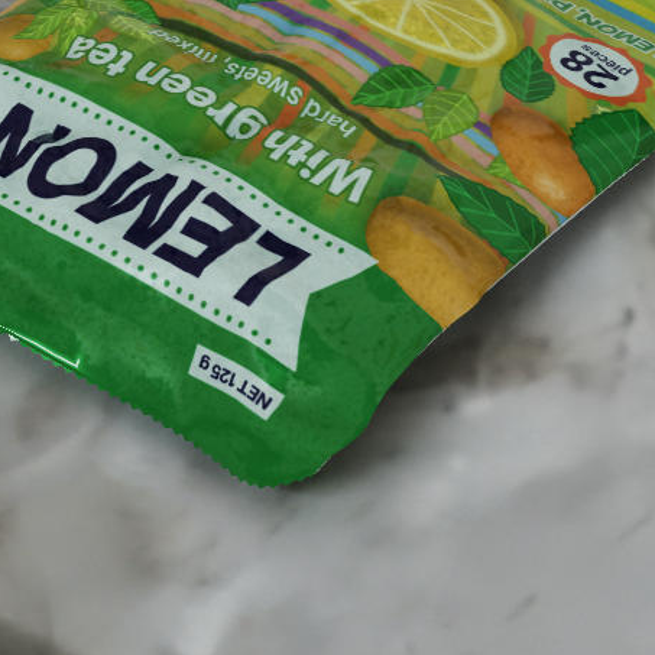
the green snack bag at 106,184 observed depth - 477 mm
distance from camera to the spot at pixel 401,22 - 503 mm
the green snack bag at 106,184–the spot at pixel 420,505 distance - 85 mm
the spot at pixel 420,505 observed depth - 457 mm
